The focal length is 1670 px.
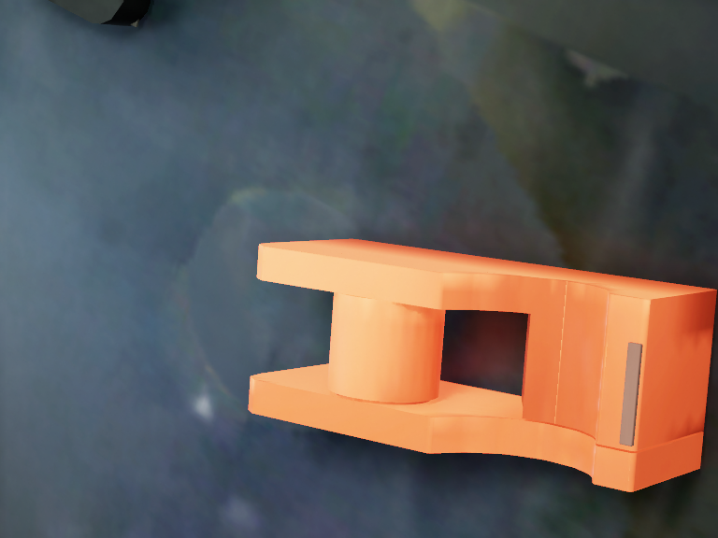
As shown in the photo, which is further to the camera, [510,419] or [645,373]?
[510,419]

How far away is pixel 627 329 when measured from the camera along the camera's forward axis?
1.054 ft

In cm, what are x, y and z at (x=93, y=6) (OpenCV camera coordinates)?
(-6.9, -6.9, 43.7)

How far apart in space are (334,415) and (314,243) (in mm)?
45

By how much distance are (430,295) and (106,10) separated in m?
0.142

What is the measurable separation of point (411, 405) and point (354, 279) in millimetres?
29

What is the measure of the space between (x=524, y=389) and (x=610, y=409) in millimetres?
26

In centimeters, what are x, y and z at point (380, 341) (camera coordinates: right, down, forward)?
(0.4, 1.5, 35.1)

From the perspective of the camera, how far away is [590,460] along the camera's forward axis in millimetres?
335

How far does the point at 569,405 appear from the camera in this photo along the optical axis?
341 mm

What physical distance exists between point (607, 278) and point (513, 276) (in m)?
0.021

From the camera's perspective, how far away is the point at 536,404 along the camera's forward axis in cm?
34.6

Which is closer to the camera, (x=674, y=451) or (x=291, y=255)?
(x=674, y=451)

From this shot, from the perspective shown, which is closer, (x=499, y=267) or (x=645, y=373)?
(x=645, y=373)

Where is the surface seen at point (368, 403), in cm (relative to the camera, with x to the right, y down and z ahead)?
(0.2, 2.9, 35.3)

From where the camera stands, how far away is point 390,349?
1.152 ft

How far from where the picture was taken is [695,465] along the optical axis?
0.346 m

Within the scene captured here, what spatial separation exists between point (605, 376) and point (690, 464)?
0.112 feet

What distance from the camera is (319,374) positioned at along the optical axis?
38.5 cm

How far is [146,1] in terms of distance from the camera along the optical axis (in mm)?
437

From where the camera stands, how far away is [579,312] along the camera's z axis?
1.111 feet
